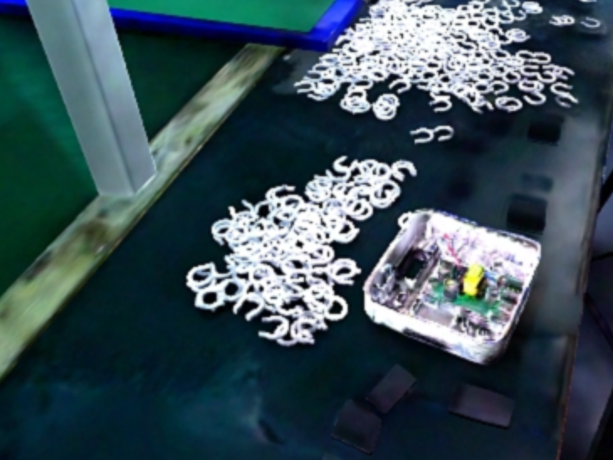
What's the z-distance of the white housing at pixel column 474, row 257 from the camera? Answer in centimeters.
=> 50.5 centimeters.
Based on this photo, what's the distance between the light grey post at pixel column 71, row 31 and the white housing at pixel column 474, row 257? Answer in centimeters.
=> 32.9 centimeters.
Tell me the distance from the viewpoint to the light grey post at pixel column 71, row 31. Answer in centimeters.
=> 47.9 centimeters.
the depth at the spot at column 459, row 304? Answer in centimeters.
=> 46.6 centimeters.
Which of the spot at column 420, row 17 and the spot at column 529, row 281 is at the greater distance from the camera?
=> The spot at column 420, row 17.
